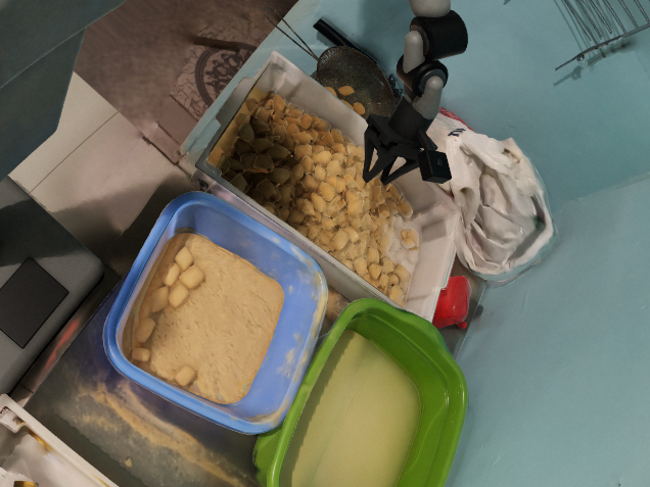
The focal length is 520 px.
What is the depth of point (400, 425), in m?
0.89
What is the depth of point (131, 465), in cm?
68.2
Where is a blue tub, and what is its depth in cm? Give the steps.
Pixel: (259, 244)
Endpoints: (131, 268), (311, 358)
Size in pixels = sqrt((311 - 131)**2 + (358 - 268)**2) = 201 px
True size ~ 28.0 cm
Depth = focal length * true size / size in pixels = 520 * 28.0 / 201 = 72.4 cm
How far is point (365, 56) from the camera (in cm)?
101.7
